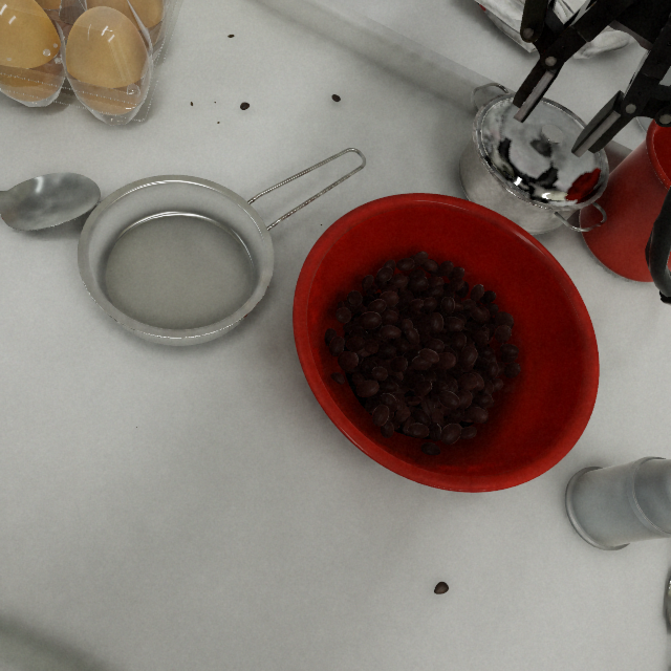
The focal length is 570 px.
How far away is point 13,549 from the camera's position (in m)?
0.255

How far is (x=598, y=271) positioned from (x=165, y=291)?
0.291 metres

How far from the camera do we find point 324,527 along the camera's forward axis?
0.288 m

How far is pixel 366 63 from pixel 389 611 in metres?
0.372

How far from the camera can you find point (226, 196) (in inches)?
12.72

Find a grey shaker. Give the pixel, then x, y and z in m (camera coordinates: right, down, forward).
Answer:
(613, 498), at (0.141, 0.083, 0.287)

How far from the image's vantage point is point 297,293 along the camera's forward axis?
0.899 ft

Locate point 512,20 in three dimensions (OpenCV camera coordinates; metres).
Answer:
(0.142, -0.254, 0.457)

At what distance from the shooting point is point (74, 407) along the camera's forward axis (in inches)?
11.24

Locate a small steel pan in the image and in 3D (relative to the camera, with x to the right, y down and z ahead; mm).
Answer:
[208, 240], at (-76, -56, 337)

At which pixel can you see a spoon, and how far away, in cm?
(55, 195), 32.1 cm

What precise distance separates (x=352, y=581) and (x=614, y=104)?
0.962ft

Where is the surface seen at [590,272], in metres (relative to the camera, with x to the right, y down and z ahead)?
(0.178, -0.044, 0.395)

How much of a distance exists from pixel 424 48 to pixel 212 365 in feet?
0.920

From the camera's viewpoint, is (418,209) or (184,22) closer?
(418,209)

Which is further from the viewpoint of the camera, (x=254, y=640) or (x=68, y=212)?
(x=68, y=212)

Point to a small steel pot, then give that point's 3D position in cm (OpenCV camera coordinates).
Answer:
[515, 209], at (11.7, -8.2, 37.0)

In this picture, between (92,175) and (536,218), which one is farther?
(536,218)

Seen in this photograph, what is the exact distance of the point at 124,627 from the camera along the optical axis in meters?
0.253

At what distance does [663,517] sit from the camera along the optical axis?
26.6 cm

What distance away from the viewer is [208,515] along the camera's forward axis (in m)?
0.279
